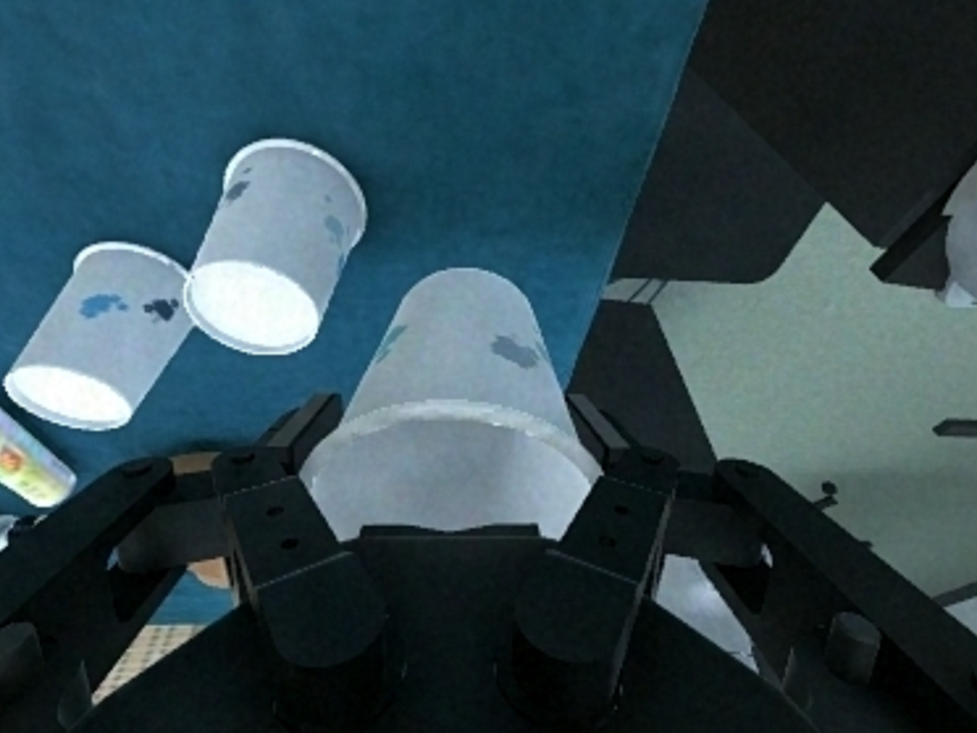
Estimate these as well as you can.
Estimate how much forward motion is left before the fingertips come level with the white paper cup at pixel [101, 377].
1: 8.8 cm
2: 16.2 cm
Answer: 1
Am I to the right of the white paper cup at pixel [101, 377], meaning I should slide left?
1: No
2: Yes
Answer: 2
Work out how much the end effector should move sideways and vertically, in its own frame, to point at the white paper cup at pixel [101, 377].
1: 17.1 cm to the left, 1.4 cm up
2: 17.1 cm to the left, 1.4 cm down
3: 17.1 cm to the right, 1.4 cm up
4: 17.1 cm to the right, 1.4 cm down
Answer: 2
